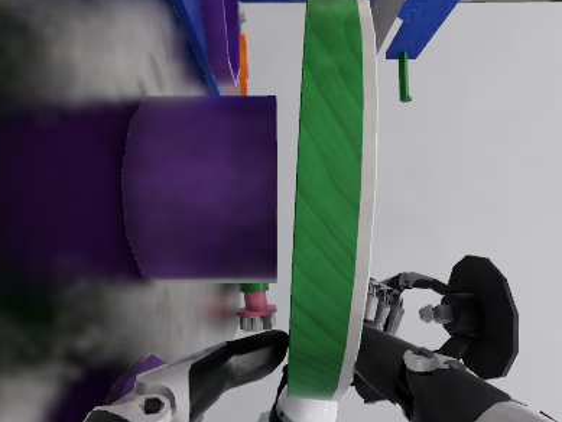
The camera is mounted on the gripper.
<question>The round brush at (254, 308) is how far from the camera?
(a) 59.5 cm
(b) 37.8 cm
(c) 24.0 cm
(d) 93.7 cm</question>
<answer>(b)</answer>
<question>What's the 3D distance the drive plate at (493, 344) to the green-white disc at (315, 362)?
(a) 12.0 cm
(b) 3.3 cm
(c) 6.3 cm
(d) 23.1 cm</question>
<answer>(d)</answer>
<question>Can you tell how far the drive plate at (493, 344) is from the camera?
(a) 8.2 cm
(b) 25.3 cm
(c) 14.4 cm</question>
<answer>(b)</answer>
